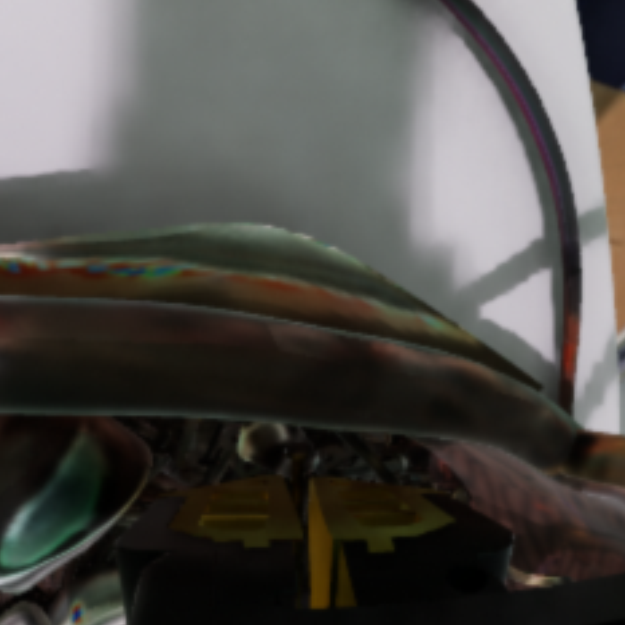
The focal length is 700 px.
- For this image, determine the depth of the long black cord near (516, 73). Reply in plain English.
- 0.141 m or so.
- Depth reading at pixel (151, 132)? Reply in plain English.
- Looks like 0.129 m.
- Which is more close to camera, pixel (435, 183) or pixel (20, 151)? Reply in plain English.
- The closer one is pixel (20, 151).
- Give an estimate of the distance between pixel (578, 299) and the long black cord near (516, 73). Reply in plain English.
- It comes to 0.073 m.
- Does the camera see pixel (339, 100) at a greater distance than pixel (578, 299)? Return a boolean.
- False
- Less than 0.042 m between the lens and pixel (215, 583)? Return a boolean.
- False
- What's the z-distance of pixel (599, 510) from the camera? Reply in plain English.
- 0.177 m from the camera.
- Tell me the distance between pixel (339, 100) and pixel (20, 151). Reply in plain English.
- Roughly 0.066 m.
